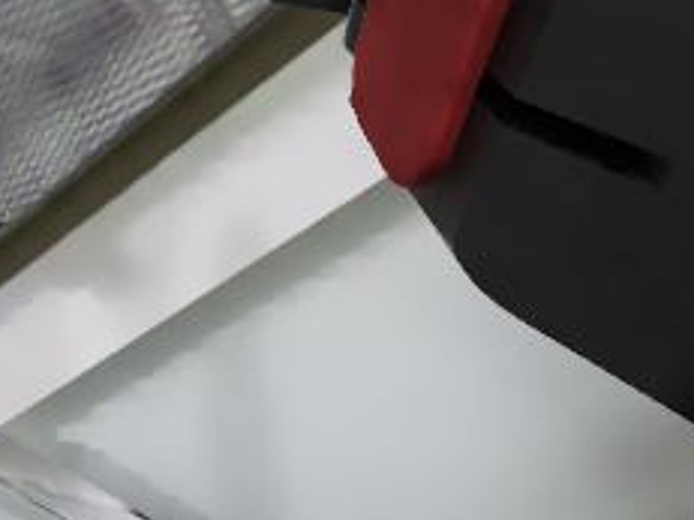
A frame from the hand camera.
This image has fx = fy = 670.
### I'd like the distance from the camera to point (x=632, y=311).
Somewhere near 2.9 inches.

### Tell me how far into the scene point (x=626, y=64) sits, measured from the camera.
Close to 2.5 inches.

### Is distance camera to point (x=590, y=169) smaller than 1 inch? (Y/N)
N.

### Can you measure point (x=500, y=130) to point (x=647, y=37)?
I'd say 0.5 inches.

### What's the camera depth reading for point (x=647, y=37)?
I'd estimate 2.4 inches.

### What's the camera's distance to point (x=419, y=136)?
Its depth is about 3.1 inches.

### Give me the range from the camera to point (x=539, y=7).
The camera is 2.5 inches from point (x=539, y=7).

